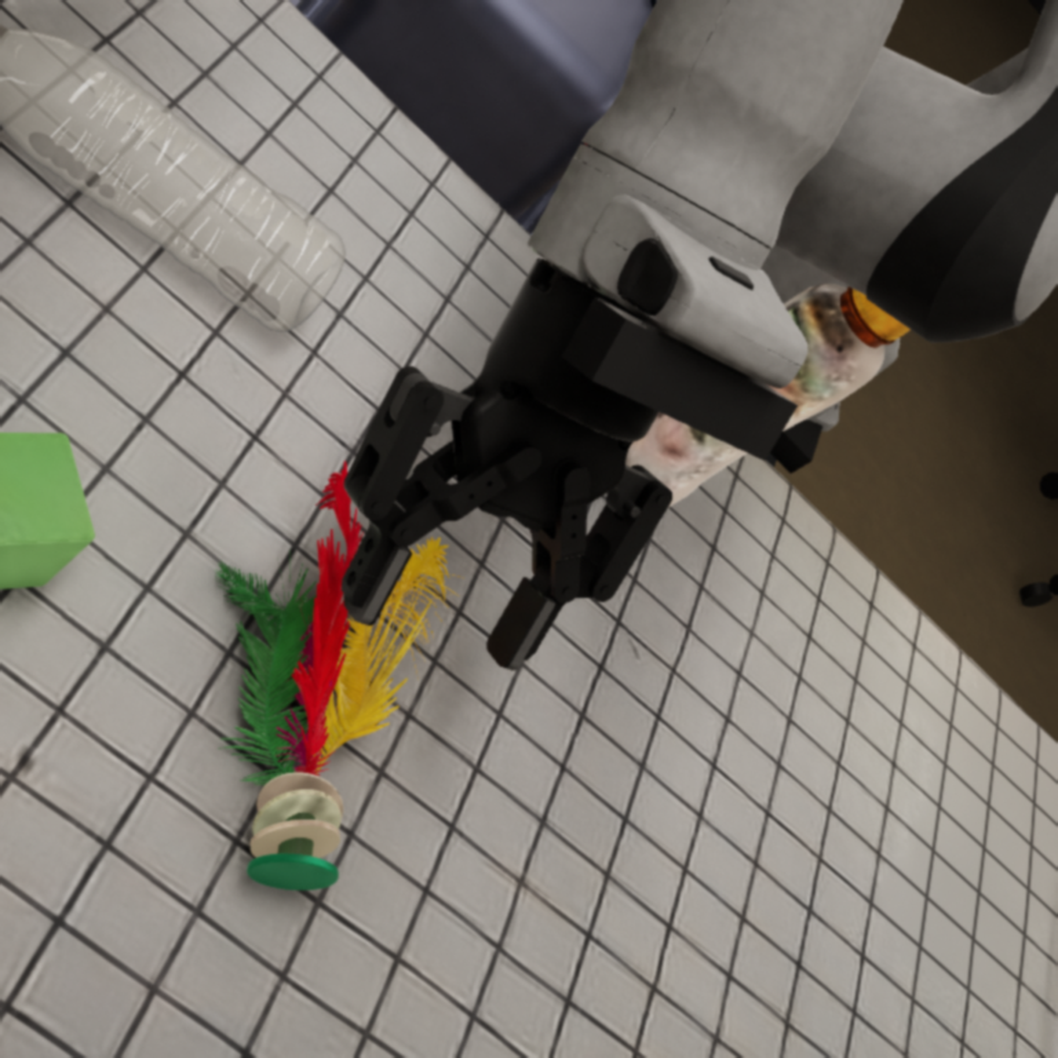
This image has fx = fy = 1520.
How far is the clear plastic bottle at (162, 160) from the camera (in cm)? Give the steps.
True span ≈ 5.7 cm
Endpoints: (121, 218), (188, 125)
Span in pixels = sqrt((188 - 121)^2 + (218 - 125)^2) = 115 px
Depth = focal length * true span / span in pixels = 1520 * 5.7 / 115 = 75.3 cm
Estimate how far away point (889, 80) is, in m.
0.63
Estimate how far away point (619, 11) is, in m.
1.17
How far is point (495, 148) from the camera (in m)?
1.15
